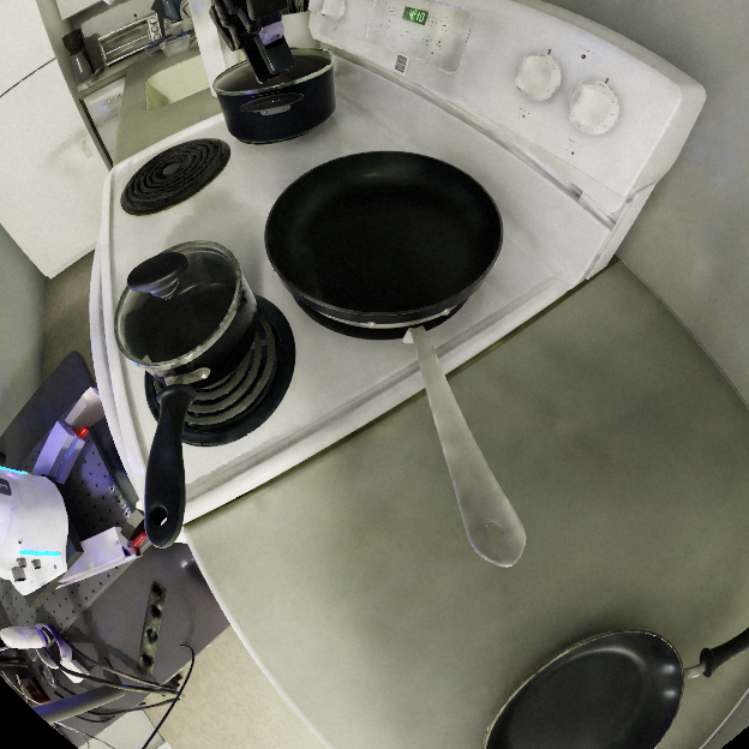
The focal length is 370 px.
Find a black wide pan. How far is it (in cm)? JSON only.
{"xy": [337, 238], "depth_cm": 43.3}
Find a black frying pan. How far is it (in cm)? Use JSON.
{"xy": [606, 670], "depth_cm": 19.1}
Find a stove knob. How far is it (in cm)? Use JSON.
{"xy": [593, 102], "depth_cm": 25.5}
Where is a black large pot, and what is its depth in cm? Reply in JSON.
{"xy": [279, 113], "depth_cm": 51.5}
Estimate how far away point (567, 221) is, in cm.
38.8
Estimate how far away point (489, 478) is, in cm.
20.9
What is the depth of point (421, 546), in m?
0.274
